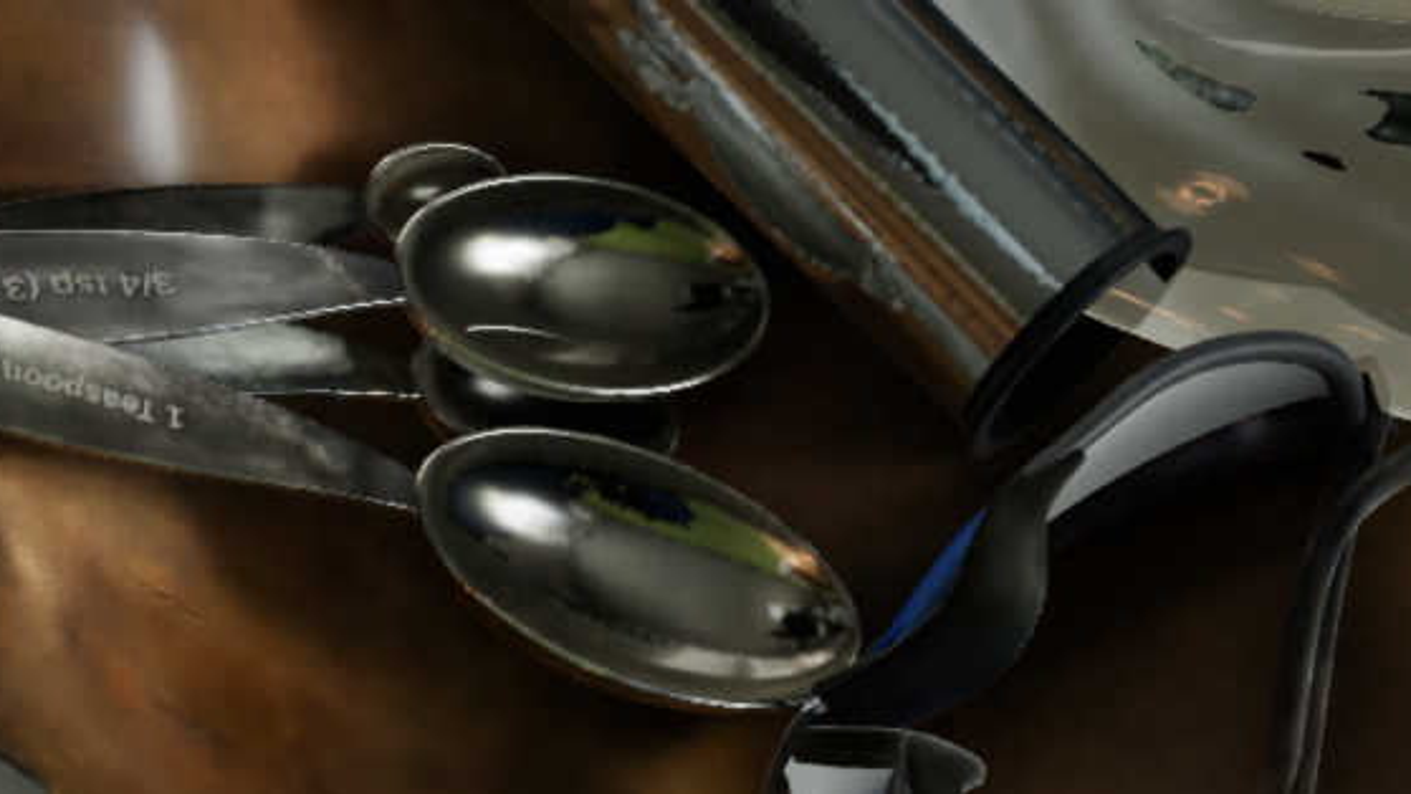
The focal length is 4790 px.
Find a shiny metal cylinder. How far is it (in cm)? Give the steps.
Pixel: (866, 178)
Edges: (764, 232), (966, 35)
Size in pixels = sqrt((966 - 764)**2 + (232 - 35)**2) = 282 px
Actual size ~ 3.0 cm
Depth = focal length * actual size / size in pixels = 4790 * 3.0 / 282 = 51.0 cm
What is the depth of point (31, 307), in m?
0.47
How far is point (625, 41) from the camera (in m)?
0.51
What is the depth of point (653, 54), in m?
0.51
